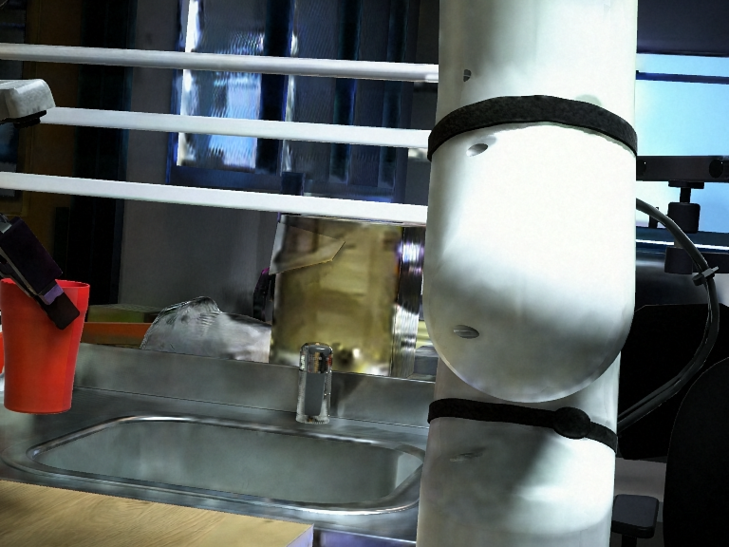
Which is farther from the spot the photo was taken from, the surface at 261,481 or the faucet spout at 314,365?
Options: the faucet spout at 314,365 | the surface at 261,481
the surface at 261,481
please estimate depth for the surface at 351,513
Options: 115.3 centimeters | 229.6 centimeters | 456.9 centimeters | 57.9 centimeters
115.3 centimeters
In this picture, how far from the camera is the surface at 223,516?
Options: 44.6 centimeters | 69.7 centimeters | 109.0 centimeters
109.0 centimeters
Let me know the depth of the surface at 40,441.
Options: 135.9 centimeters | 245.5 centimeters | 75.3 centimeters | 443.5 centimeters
135.9 centimeters
